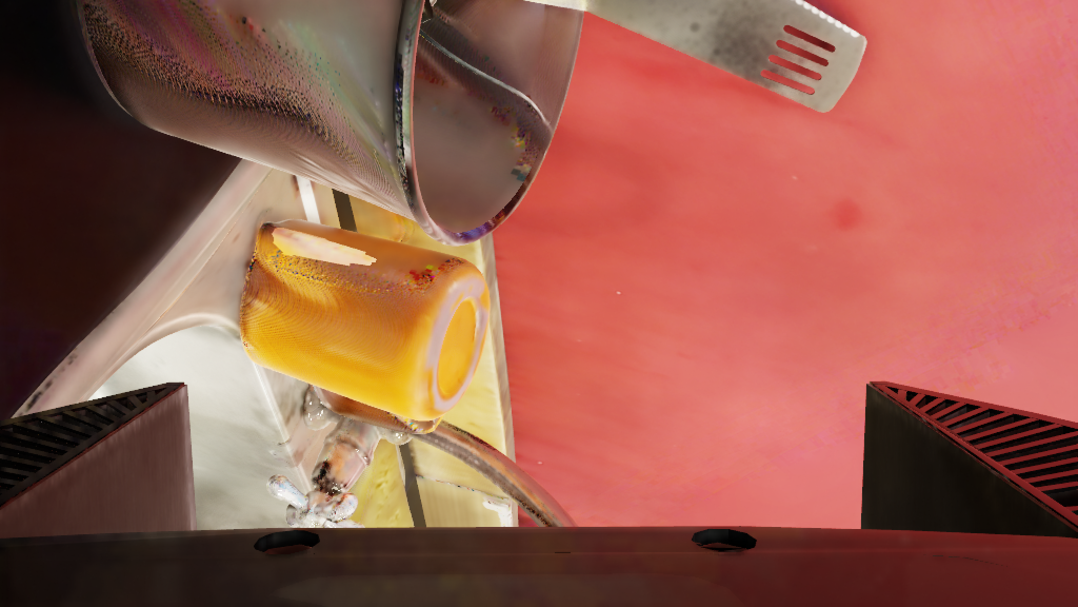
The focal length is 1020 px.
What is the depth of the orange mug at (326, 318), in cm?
51.6
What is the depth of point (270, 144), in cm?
34.3
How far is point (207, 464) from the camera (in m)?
0.64
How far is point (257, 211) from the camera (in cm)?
49.6
